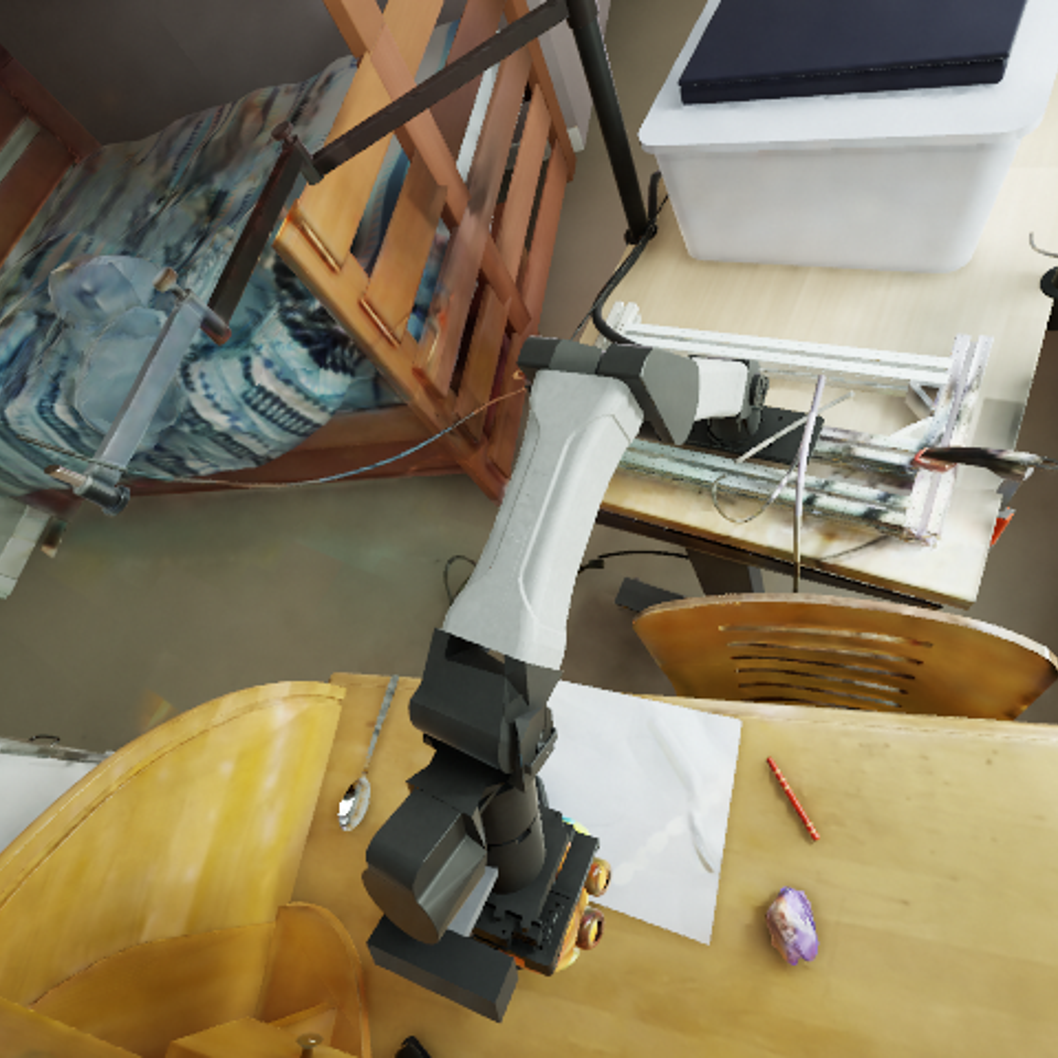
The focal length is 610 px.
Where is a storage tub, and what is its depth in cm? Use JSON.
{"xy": [765, 203], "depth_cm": 83.3}
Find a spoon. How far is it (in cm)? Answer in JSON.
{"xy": [347, 823], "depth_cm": 76.8}
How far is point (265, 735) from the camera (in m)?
0.733
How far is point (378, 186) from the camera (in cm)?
172.0
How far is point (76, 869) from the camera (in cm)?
53.5
